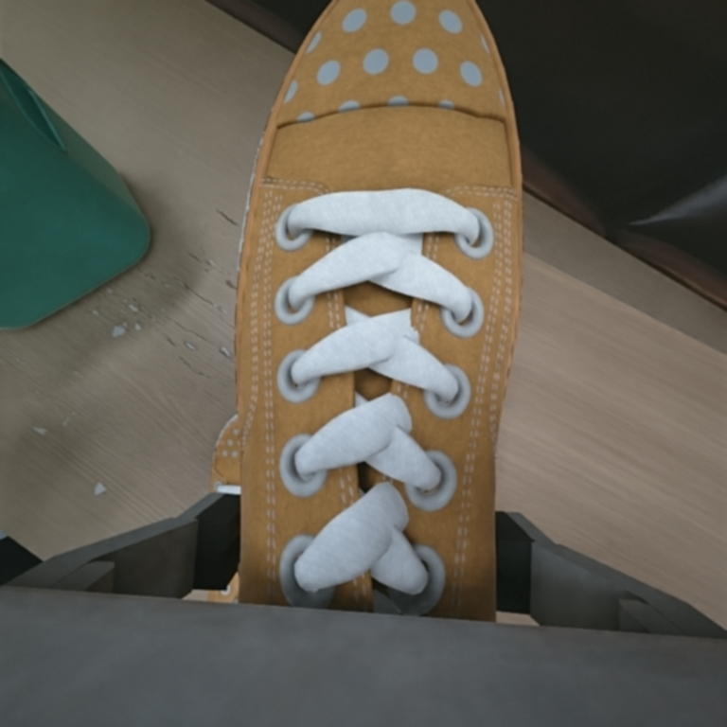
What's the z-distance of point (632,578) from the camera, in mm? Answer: It's roughly 50 millimeters from the lens.
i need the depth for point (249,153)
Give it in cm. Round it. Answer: Point (249,153) sits about 32 centimeters away.
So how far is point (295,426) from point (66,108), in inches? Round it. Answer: Roughly 23 inches.
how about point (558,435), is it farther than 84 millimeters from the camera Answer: Yep
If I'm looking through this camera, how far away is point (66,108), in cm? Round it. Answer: Roughly 32 centimeters.
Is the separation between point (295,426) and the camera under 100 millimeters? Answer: Yep
